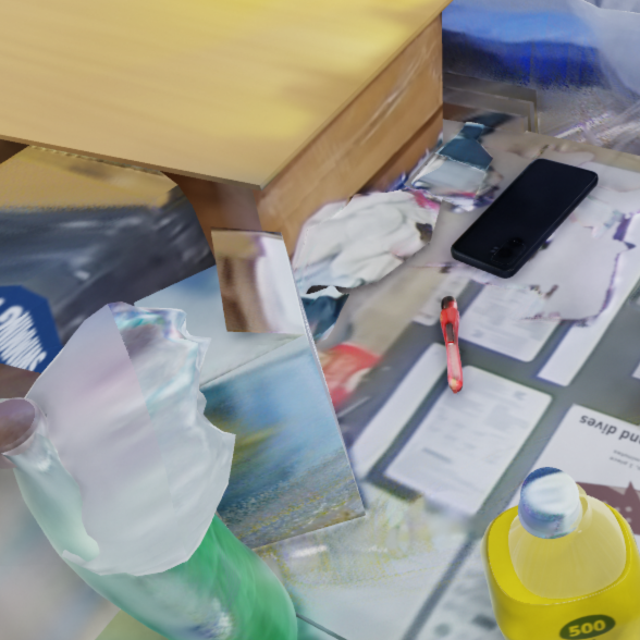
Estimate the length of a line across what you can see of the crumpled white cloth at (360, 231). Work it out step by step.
Real size ~ 8.0 cm
Edge pixels: (344, 208), (389, 272)
Apparent size = sqrt((389 - 344)**2 + (272 - 208)**2) = 78 px
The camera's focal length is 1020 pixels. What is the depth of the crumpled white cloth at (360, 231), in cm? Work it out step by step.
Depth = focal length * real size / apparent size = 1020 * 8.0 / 78 = 104.6 cm
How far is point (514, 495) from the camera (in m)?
0.805
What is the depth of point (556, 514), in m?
0.556
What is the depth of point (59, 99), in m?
1.007
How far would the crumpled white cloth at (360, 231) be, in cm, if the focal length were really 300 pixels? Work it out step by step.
Depth = focal length * real size / apparent size = 300 * 8.0 / 78 = 30.8 cm
